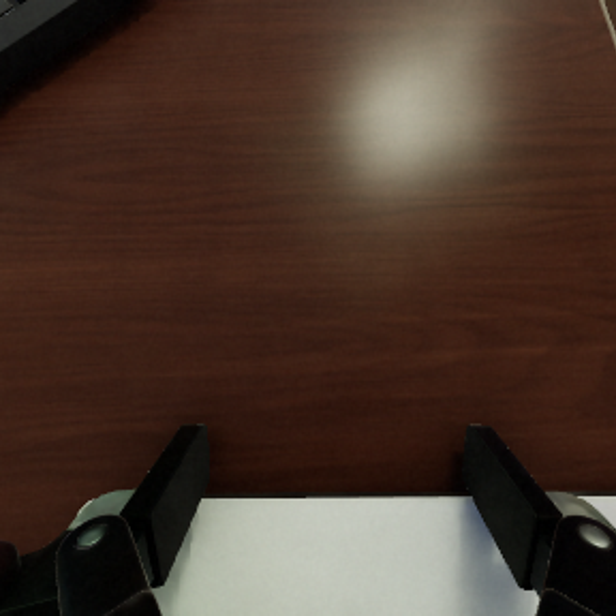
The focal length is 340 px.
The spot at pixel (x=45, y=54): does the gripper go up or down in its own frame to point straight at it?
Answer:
up
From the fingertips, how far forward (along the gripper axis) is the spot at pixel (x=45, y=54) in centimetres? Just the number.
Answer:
6.9
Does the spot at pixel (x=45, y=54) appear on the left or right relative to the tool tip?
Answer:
left
